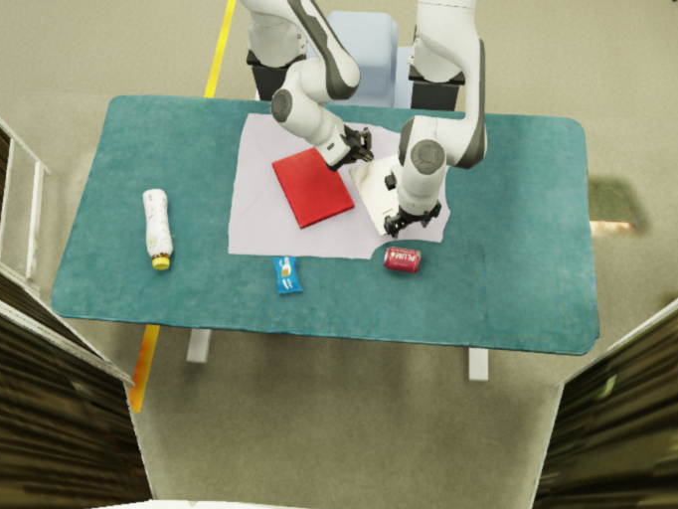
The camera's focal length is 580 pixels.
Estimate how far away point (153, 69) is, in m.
2.675
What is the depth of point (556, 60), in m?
2.651
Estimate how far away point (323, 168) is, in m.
1.617
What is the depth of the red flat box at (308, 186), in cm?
163.8
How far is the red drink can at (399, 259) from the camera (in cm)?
148.2
